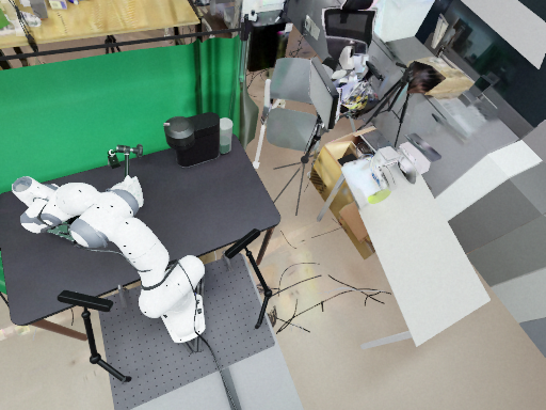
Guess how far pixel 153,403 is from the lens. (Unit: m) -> ~1.28 meters
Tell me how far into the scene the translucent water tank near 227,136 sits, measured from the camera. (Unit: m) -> ~1.78 meters
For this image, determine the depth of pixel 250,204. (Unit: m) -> ~1.78 meters
